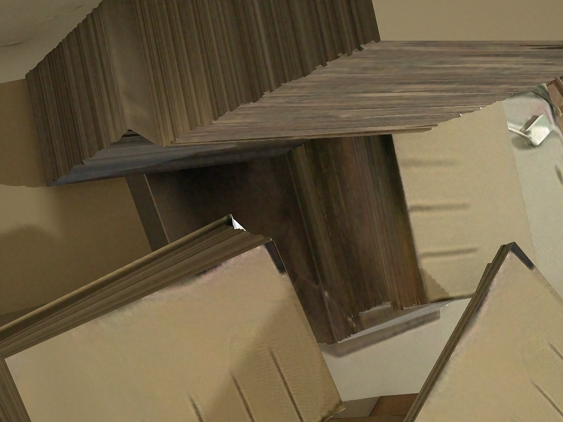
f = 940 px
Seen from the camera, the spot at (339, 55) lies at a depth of 69.6 centimetres.
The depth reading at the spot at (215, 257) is 100.3 centimetres.
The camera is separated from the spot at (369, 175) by 116.3 centimetres.
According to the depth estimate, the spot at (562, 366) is 107.2 centimetres from the camera.
